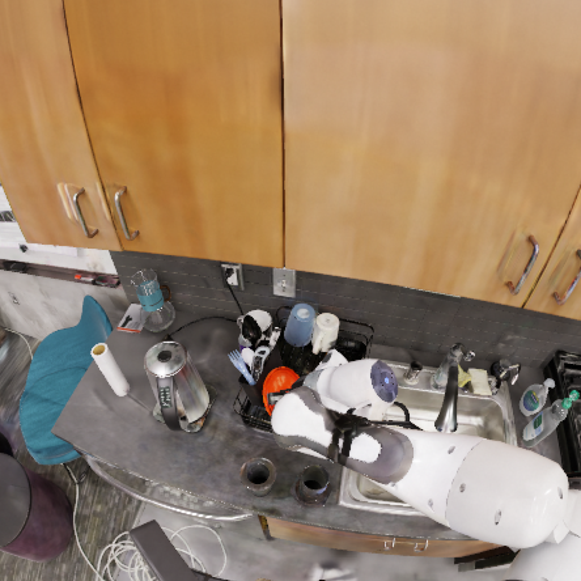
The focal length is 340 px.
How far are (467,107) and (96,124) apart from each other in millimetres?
566

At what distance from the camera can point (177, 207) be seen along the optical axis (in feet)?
1.825

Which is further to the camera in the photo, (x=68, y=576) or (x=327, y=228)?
(x=68, y=576)

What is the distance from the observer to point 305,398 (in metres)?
0.468

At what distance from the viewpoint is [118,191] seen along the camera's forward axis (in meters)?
0.526

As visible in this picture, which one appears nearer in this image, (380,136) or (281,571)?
(380,136)

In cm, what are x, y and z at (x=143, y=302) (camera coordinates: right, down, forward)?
(-48.9, 3.8, 106.2)

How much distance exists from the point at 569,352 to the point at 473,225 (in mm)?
928

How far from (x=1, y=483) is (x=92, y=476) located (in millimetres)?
547

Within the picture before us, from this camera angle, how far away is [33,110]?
17.63 inches

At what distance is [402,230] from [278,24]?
0.345 meters

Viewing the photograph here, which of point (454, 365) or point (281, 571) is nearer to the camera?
point (454, 365)

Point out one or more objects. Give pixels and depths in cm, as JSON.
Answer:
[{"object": "white mug", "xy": [319, 338], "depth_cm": 97.4}, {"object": "clear dish soap bottle", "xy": [537, 433], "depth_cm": 76.0}, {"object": "cabinet door", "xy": [47, 183], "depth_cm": 56.1}, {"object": "pouf", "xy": [9, 513], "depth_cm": 88.8}, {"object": "silver kettle", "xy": [165, 359], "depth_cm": 76.6}]

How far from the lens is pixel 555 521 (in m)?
0.193

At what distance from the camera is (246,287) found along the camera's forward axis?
3.505 ft

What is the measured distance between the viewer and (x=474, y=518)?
0.240 meters

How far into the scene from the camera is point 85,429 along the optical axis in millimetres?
840

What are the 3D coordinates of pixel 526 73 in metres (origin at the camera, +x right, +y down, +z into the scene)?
(0.304, -0.278, 0.301)
